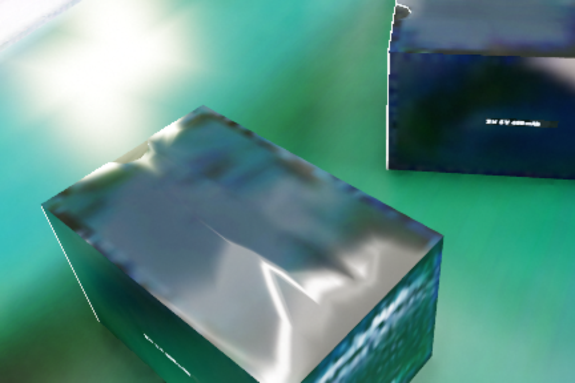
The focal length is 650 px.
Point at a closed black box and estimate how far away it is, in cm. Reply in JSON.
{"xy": [253, 282], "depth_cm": 19.0}
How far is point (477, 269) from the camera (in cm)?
28.0
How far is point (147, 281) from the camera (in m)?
0.193
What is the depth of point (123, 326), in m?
0.236
